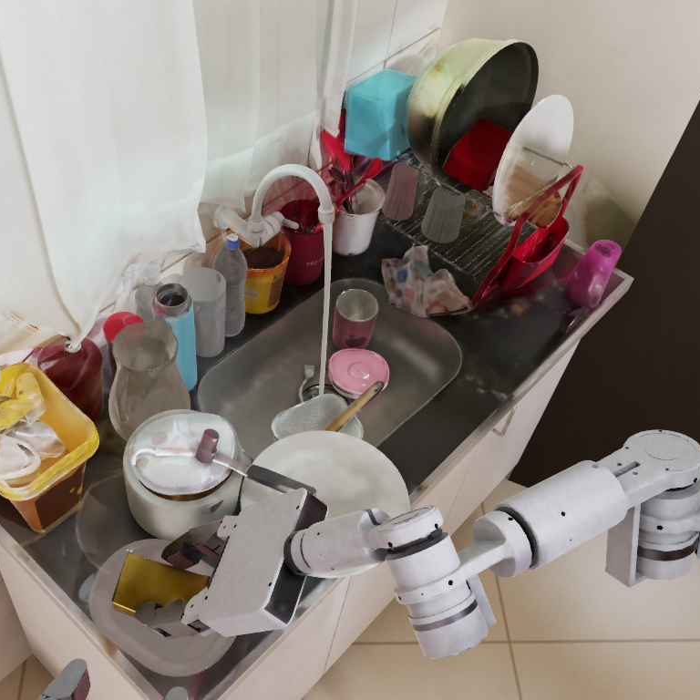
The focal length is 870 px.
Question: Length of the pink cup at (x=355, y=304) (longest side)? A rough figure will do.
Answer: 0.1 m.

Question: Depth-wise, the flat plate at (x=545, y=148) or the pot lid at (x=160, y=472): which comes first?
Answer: The pot lid.

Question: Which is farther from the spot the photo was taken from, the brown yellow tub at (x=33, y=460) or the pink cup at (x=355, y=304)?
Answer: The pink cup.

